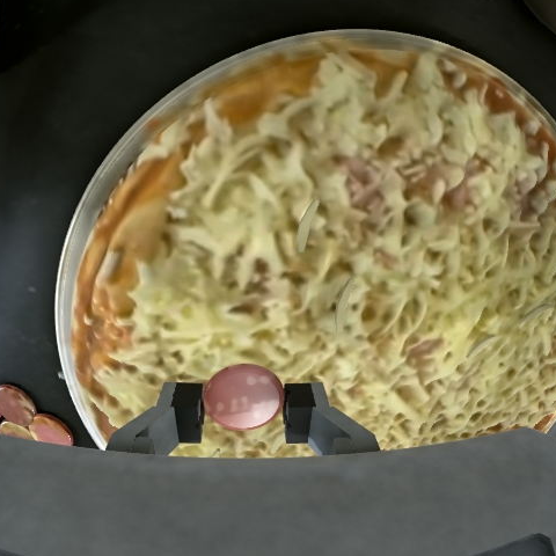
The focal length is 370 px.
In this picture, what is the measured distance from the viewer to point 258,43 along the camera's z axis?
0.140 metres

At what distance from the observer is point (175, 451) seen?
0.190 m

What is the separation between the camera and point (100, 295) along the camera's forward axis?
15.2 centimetres

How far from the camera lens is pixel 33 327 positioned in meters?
0.177

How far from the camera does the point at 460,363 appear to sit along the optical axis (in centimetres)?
18.6

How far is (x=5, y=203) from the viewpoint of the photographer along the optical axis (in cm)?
15.2

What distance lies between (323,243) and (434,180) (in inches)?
2.25

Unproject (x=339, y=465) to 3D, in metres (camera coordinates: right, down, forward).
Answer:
(0.016, 0.047, 0.085)

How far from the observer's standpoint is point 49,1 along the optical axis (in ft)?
0.392

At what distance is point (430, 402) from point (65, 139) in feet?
0.773

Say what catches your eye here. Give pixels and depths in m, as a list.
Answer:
- sausage slice (233, 386): 0.132 m

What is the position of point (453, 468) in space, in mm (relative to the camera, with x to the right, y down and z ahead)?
(47, 49, 81)

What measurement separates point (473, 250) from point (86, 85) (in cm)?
19.8

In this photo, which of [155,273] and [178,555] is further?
[155,273]

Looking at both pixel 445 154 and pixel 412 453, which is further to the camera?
pixel 445 154

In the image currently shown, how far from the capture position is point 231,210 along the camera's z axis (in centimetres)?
14.3

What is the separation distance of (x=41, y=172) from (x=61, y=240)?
0.119 feet

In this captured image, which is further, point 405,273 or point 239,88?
point 405,273
